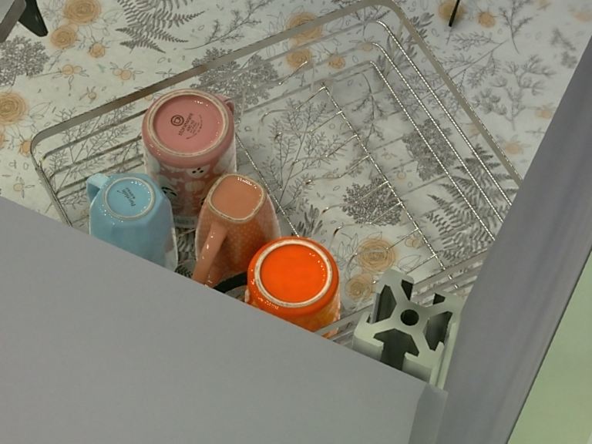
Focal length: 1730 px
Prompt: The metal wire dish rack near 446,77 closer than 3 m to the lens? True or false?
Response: True.

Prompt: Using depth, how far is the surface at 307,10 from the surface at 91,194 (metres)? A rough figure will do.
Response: 0.3 m.

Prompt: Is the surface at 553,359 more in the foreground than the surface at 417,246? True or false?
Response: False.

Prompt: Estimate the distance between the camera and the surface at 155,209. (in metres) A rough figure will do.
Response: 1.6 m.

